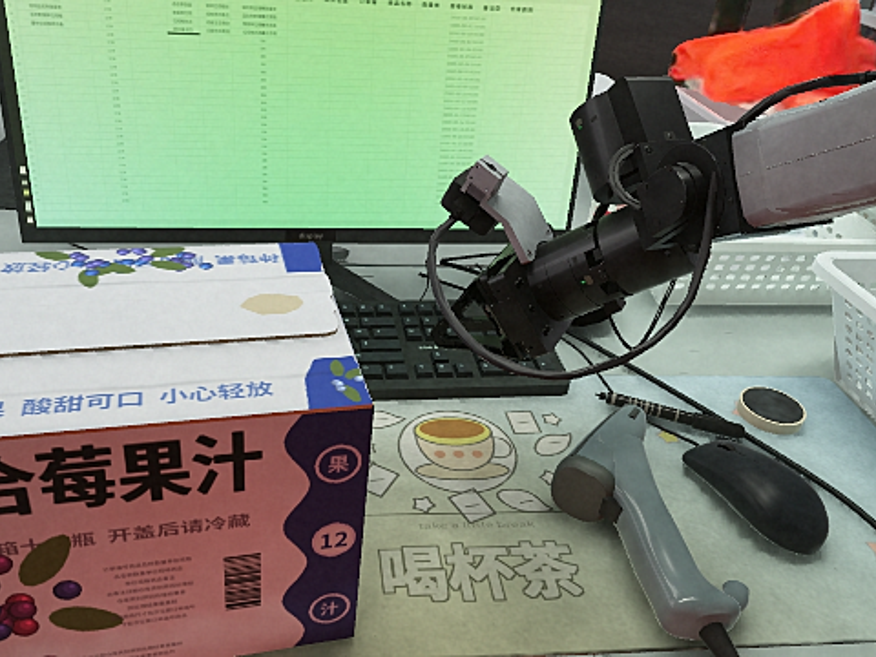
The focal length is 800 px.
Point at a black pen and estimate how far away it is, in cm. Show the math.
Pixel: (652, 407)
Edges: (595, 395), (744, 433)
Size in the image = √((744 − 595)² + (433 − 395)²) = 154 px
True size ≈ 13.3 cm
Depth = focal length × true size ÷ size in the image = 800 × 13.3 ÷ 154 = 69.1 cm
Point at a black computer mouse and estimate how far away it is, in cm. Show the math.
Pixel: (803, 522)
Edges: (712, 441), (823, 544)
Size in the image = √((823 − 712)² + (544 − 441)²) = 151 px
True size ≈ 11.4 cm
Depth = focal length × true size ÷ size in the image = 800 × 11.4 ÷ 151 = 60.4 cm
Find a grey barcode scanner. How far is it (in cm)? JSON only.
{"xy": [594, 473], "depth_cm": 59.5}
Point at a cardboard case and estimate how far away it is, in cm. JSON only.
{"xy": [106, 385], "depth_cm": 40.9}
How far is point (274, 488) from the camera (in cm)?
43.0
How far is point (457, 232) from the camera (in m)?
0.825
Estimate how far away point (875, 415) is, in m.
0.778
